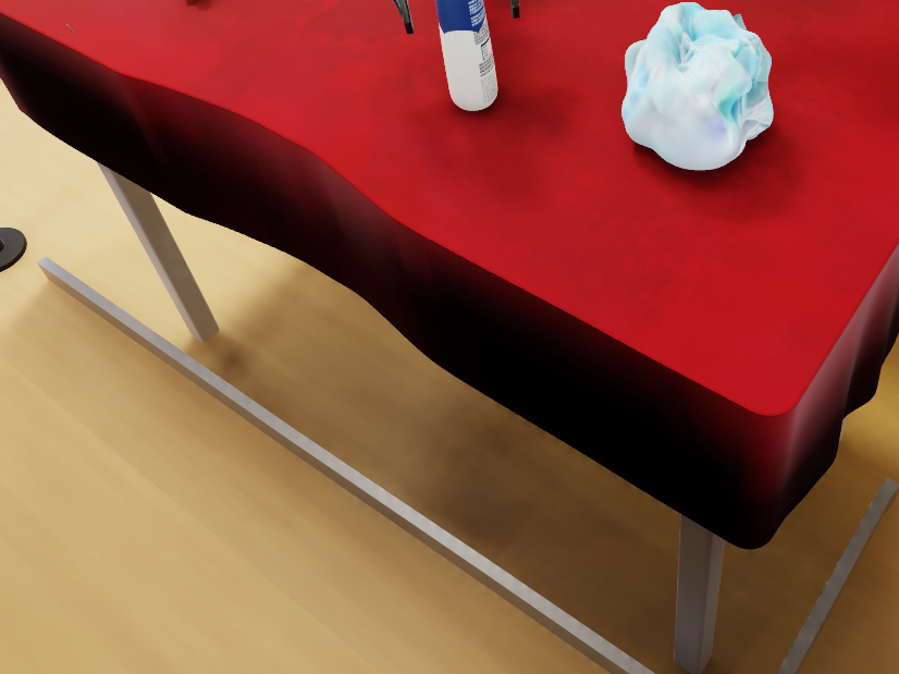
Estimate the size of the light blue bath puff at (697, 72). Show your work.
Real size ~ 15.9 cm
Edges: (697, 3), (697, 169)
Size in the image = 169 - 3 = 166 px
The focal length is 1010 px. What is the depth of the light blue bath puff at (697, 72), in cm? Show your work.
Distance from the camera = focal length * real size / size in the image = 1010 * 15.9 / 166 = 96.7 cm
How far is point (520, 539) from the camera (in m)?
1.52
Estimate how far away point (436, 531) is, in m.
1.49
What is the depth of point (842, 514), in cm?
151.7
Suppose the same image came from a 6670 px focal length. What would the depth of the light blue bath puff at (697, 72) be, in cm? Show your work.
Distance from the camera = focal length * real size / size in the image = 6670 * 15.9 / 166 = 638.9 cm
